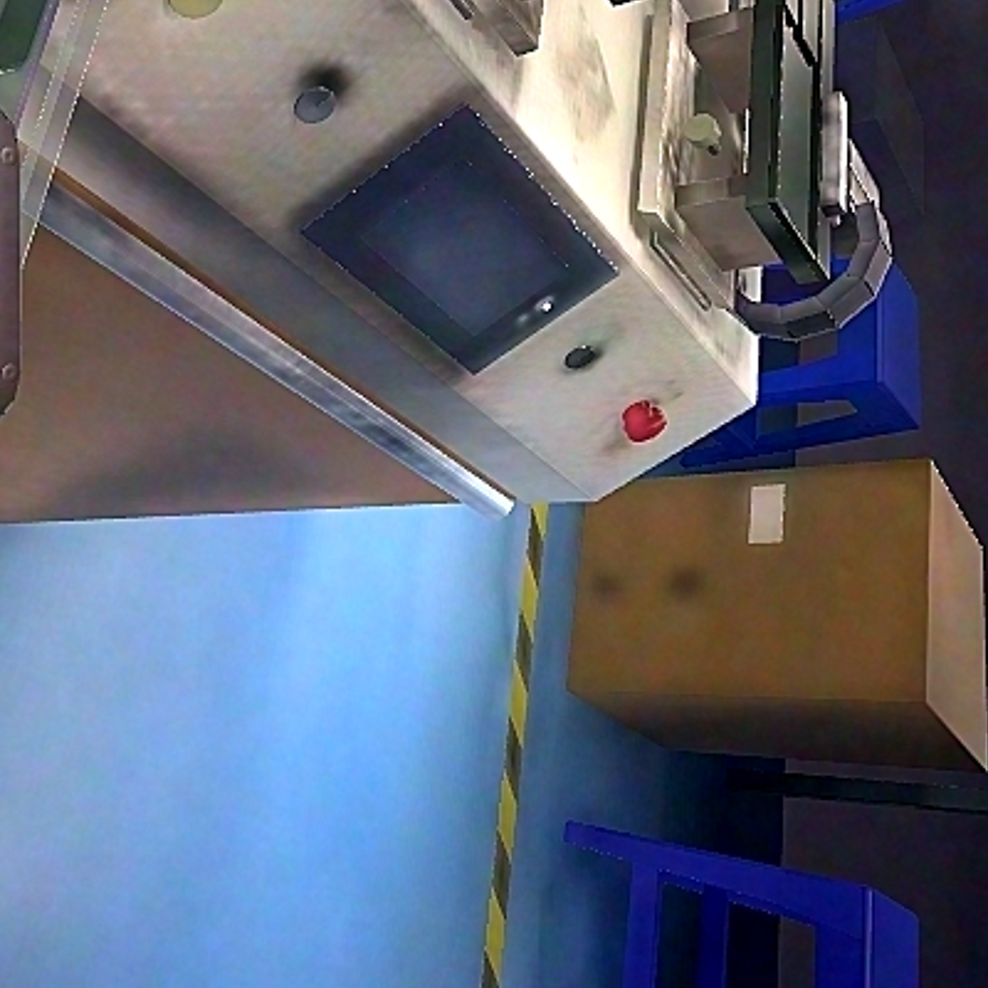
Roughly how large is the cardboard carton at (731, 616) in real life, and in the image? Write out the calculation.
Physical span ≈ 64.9 cm
Opposite edges: (573, 616), (984, 616)
Span in the image = 984 - 573 = 411 px
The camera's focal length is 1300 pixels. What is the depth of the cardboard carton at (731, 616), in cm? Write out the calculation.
Distance from the camera = focal length × physical span / span in the image = 1300 × 64.9 / 411 = 205.3 cm
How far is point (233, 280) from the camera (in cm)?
62.8
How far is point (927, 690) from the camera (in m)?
1.782
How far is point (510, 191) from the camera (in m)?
0.601
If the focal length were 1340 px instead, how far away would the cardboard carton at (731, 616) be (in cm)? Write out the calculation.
Distance from the camera = focal length × physical span / span in the image = 1340 × 64.9 / 411 = 211.6 cm
